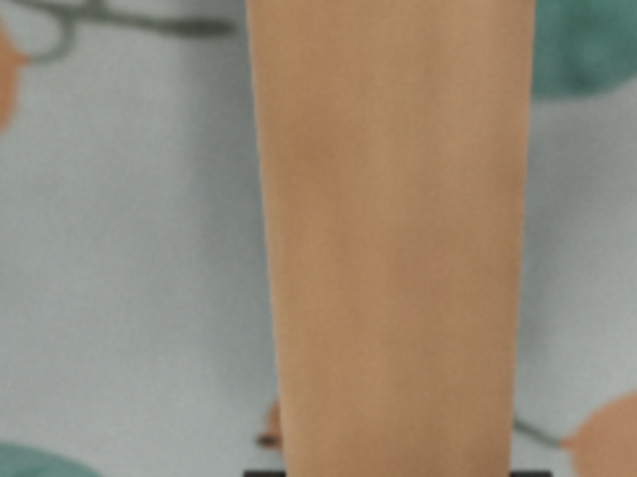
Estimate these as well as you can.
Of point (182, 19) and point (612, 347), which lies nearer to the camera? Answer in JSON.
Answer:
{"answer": "point (182, 19)"}
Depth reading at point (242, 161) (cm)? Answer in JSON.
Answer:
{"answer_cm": 20.4}
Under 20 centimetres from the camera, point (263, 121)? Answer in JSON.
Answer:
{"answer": true}
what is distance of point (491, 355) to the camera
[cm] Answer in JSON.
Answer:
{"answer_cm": 16.2}
